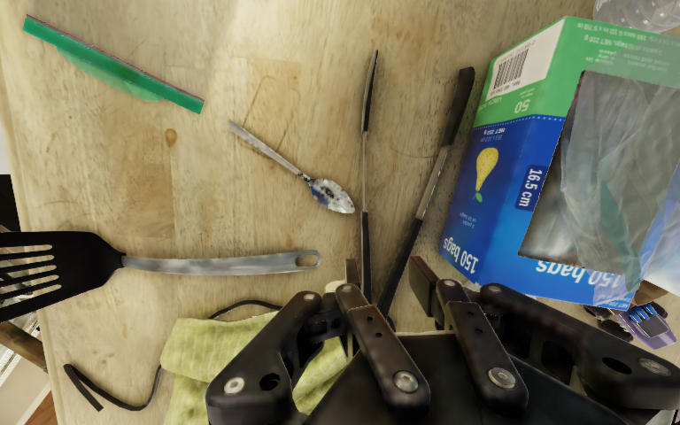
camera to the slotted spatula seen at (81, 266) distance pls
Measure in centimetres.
Around 25.6 centimetres.

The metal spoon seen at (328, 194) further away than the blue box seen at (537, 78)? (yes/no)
Yes.

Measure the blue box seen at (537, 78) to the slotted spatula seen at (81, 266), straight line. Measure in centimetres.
Around 44.9 centimetres.

